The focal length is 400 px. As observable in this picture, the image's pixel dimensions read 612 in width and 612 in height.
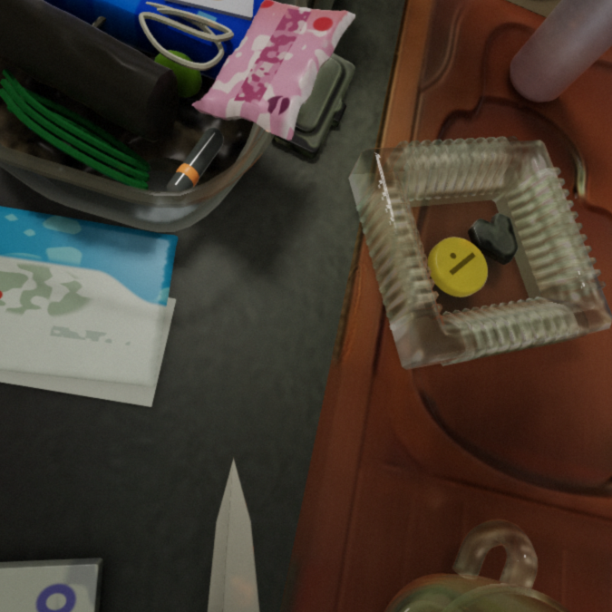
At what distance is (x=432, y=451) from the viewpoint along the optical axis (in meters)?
0.285

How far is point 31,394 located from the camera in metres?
0.219

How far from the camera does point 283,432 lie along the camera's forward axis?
257mm

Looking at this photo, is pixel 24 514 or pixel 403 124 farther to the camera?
pixel 403 124

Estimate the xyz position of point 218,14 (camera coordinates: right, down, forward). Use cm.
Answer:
(-5.7, -17.6, 26.5)

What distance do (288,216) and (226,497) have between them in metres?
0.223

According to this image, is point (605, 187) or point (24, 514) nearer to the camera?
point (24, 514)

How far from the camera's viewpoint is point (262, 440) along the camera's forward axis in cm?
25.1

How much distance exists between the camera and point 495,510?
283mm

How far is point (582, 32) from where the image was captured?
38.3 centimetres

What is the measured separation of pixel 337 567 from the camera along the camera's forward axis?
23.7 cm

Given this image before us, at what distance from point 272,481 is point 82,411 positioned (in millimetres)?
129

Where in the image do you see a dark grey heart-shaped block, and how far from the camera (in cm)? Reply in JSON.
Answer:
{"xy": [488, 238], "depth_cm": 34.1}

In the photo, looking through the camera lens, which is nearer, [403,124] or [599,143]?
[403,124]

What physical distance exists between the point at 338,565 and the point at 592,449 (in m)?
0.230

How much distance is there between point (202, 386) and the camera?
0.252m

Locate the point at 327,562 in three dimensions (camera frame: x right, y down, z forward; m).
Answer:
(0.013, 0.165, 0.236)

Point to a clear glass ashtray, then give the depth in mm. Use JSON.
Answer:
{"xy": [392, 184], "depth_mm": 310}

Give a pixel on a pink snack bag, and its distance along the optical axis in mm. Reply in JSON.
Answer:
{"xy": [284, 51], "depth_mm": 244}

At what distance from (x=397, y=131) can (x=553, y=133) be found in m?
0.174
